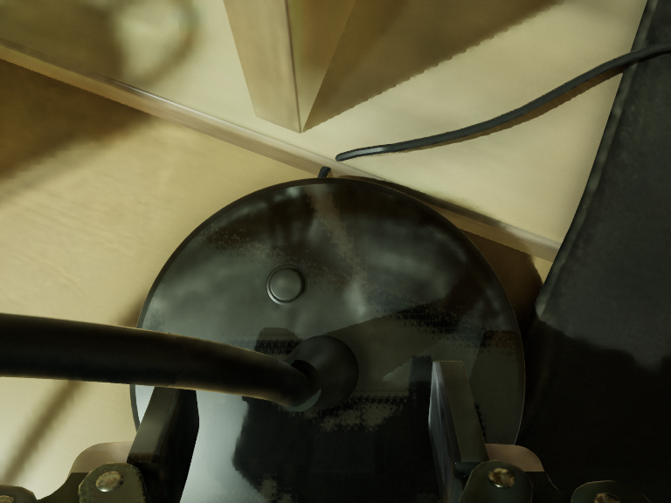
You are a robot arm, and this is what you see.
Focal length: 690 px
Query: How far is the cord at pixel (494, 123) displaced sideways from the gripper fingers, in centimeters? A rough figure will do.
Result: 6 centimeters right
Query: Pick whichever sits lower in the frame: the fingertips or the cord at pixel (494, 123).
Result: The fingertips
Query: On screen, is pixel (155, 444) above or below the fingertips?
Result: Below
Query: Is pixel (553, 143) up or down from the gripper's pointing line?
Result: Up
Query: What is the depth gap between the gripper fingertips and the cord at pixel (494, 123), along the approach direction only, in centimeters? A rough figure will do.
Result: About 6 centimeters
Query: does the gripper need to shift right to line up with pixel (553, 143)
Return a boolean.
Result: True
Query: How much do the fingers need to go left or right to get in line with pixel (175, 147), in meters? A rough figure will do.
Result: 0.05 meters left
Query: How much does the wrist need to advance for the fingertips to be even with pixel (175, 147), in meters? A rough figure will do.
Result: About 0.09 meters
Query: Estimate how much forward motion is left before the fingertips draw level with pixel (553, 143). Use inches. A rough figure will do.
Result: About 3 inches
